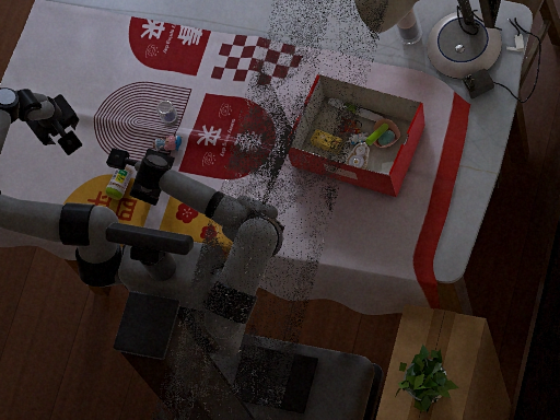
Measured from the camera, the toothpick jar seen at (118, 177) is 4.61 meters away.
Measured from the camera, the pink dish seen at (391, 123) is 4.54 meters away.
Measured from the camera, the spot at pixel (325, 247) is 4.48 meters away.
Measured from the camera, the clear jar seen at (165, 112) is 4.63 meters away.
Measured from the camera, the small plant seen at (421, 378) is 4.27 meters away.
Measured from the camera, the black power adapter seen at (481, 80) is 4.53 meters away.
